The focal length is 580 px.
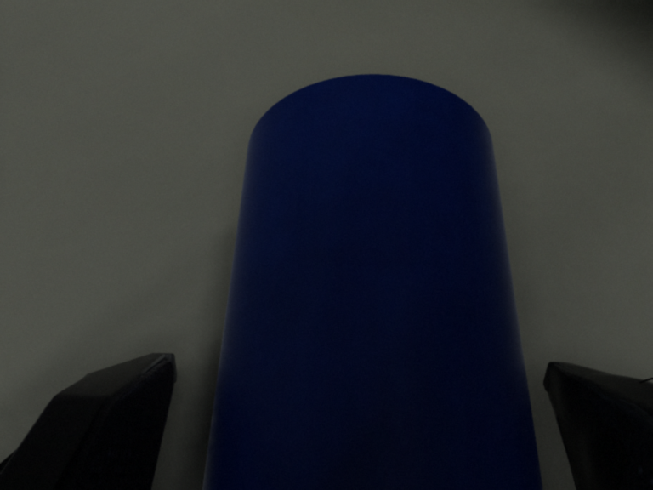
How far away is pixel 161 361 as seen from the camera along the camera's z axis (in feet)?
0.323

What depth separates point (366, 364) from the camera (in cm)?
7.2

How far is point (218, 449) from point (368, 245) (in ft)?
0.114

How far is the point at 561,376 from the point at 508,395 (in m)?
0.024

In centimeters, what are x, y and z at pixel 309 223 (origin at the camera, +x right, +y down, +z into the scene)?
(-0.3, -0.3, 8.5)

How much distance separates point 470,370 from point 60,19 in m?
0.168

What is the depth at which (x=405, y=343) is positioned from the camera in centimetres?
7.4

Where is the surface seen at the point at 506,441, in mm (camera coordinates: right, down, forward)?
(23, 25, 73)

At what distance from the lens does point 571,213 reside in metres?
0.145

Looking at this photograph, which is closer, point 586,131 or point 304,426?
point 304,426

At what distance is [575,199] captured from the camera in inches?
5.81

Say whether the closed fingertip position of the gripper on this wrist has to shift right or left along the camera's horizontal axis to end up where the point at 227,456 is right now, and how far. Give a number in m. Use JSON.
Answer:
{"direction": "left", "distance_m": 0.020}

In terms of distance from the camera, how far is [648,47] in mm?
177

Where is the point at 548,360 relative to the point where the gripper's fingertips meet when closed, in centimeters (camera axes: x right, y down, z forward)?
(4.2, 0.3, 2.1)

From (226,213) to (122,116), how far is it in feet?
0.145

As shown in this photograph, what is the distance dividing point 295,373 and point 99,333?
70 millimetres

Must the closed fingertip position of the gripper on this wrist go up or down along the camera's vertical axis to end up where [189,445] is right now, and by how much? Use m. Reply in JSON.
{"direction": "down", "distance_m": 0.018}

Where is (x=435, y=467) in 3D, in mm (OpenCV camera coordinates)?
(13, 26, 67)

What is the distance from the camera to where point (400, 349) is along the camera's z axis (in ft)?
0.241

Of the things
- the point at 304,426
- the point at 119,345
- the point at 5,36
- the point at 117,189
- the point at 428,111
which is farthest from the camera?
the point at 5,36

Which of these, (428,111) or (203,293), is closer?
(428,111)

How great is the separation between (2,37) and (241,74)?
2.92 inches

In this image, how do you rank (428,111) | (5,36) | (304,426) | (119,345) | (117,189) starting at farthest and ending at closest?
(5,36), (117,189), (119,345), (428,111), (304,426)

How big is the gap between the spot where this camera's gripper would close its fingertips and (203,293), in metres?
0.046

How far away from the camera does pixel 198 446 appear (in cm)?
11.5

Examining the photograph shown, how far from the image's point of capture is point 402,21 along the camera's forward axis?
181 millimetres

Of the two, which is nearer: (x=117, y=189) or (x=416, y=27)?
(x=117, y=189)
